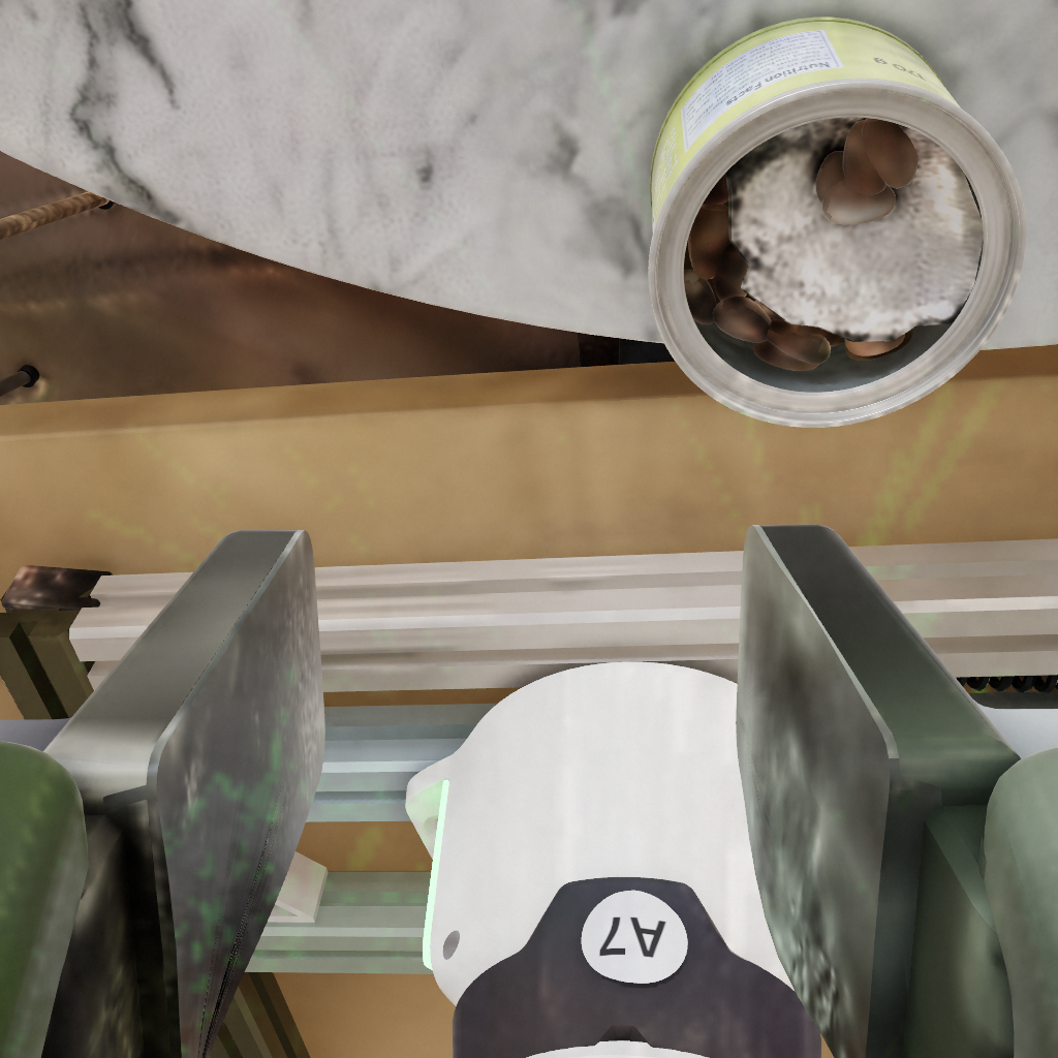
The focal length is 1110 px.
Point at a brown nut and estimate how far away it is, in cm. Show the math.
Location: (743, 320)
Endpoints: (713, 308), (769, 327)
Span in the image = √((769 - 713)² + (327 - 308)²) = 59 px
True span ≈ 1.6 cm
Depth = focal length · true span / span in the image = 1110 · 1.6 / 59 = 30.1 cm
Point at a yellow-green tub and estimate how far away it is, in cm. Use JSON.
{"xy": [759, 106], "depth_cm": 23.9}
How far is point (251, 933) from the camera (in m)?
0.071
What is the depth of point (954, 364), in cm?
27.3
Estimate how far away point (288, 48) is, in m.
0.299
